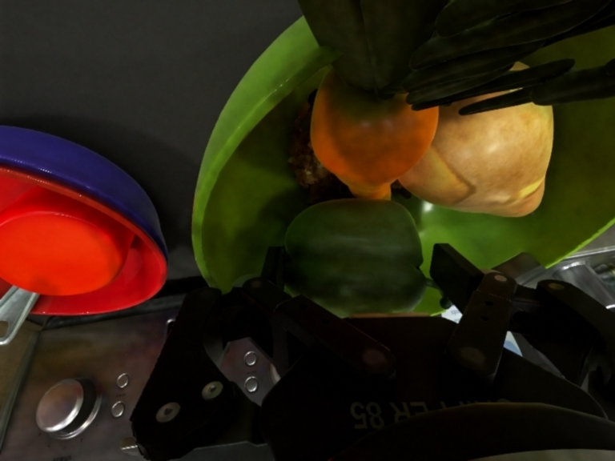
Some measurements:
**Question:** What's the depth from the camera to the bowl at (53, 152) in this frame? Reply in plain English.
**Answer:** Seen from the camera, the bowl at (53, 152) lies at a depth of 132 millimeters.

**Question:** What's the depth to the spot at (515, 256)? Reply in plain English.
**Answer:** The camera's distance to the spot at (515, 256) comes out to 173 millimeters.

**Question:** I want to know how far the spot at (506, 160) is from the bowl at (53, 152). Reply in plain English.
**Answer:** In the real scene, the spot at (506, 160) and the bowl at (53, 152) are separated by 197 millimeters, point to point.

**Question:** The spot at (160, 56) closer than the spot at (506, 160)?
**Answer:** No.

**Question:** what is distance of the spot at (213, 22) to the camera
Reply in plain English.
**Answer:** The spot at (213, 22) appears at a camera distance of 126 millimeters.

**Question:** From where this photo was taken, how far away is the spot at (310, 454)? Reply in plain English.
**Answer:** The camera's distance to the spot at (310, 454) comes out to 58 millimeters.

